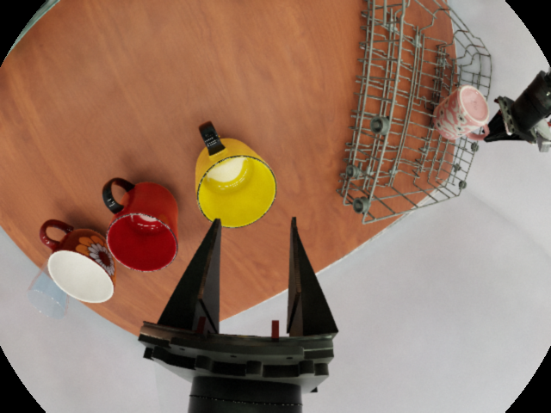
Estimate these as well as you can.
The red cup at 141,212 and the pink patterned cup at 470,102 are 53 cm apart.
The picture puts the red cup at 141,212 at a depth of 19 cm.
The distance from the camera to the grey wire dish rack at 380,123 is 24 cm.
From the yellow cup at 236,199 to the grey wire dish rack at 380,123 it is 22 cm.
